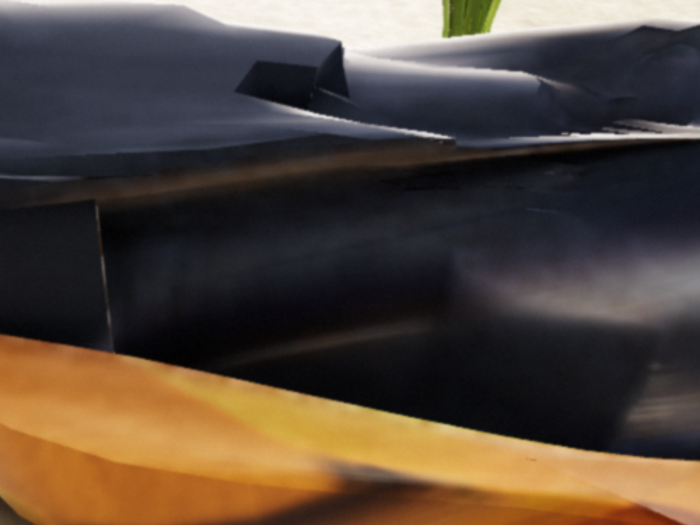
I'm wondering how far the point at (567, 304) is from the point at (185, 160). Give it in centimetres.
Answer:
8.6 centimeters
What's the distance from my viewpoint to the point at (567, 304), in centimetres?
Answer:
29.8 centimeters
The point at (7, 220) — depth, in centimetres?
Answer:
29.1 centimeters
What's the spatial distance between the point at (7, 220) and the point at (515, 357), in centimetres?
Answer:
11.3 centimeters
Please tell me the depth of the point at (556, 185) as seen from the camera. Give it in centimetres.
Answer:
30.2 centimeters
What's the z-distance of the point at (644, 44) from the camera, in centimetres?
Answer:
31.0 centimeters
